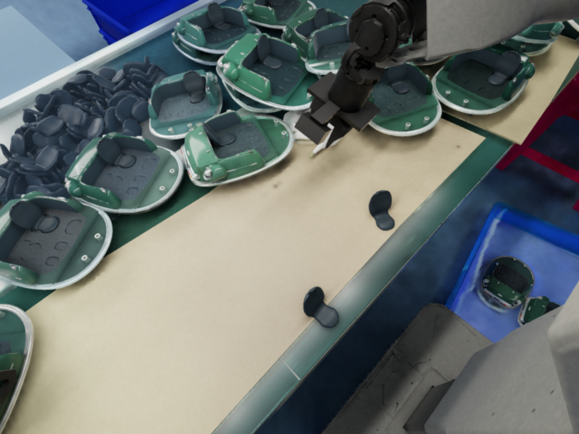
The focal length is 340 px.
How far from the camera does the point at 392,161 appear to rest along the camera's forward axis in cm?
59.8

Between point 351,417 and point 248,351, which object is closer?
point 248,351

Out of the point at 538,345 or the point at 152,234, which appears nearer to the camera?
the point at 538,345

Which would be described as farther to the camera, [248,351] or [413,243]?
[413,243]

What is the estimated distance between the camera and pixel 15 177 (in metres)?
0.59

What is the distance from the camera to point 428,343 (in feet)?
2.85

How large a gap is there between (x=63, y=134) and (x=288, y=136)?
1.471 feet

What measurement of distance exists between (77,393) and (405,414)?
688 mm

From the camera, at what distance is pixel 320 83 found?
0.53m

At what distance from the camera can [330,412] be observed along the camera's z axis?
1.03 metres

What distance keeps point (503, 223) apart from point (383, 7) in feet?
3.93

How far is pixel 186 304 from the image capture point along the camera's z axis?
1.601 ft

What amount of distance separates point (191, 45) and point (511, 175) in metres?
1.36

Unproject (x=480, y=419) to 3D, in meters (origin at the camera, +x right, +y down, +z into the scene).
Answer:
(0.203, 0.215, 0.361)

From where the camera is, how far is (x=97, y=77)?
72.5 cm

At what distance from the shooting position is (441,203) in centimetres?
54.9

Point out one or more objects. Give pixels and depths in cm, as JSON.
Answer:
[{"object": "green shell", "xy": [186, 97], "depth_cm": 69.6}]

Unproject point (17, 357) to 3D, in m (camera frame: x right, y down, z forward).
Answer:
(-0.334, 0.173, 0.424)
